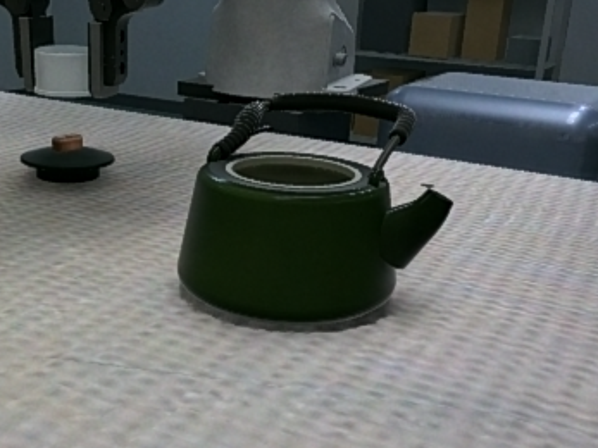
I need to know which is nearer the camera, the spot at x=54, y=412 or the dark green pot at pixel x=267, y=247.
spot at x=54, y=412
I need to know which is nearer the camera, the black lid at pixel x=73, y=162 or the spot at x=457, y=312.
spot at x=457, y=312
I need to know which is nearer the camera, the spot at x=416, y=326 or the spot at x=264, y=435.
spot at x=264, y=435
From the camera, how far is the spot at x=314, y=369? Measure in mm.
308
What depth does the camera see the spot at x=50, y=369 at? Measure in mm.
292
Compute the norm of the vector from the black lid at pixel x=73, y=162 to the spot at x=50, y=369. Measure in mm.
259
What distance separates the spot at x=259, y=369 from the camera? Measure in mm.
305
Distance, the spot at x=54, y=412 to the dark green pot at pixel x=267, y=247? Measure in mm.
108
